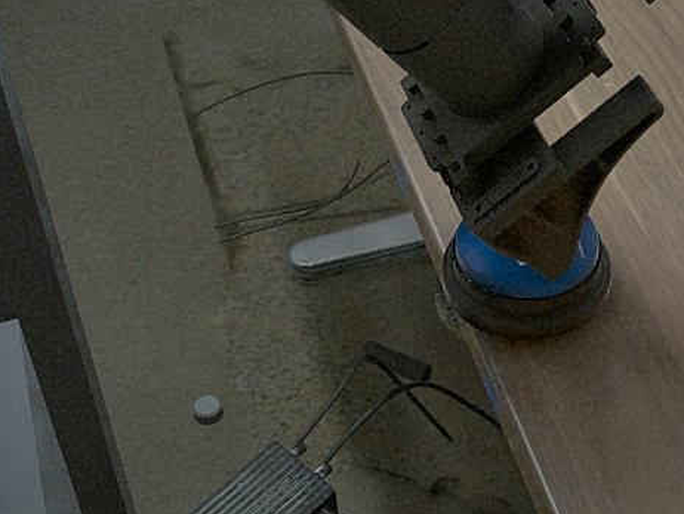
Seen from the camera, the surface at <190, 217> lies at a depth of 2.15 m.
The surface at <200, 68> has a depth from the camera of 2.40 m.
The range from the camera to the surface at <434, 0> is 0.62 m.
The vector from the surface at <19, 120> to the surface at <190, 217> has a length of 0.91 m.
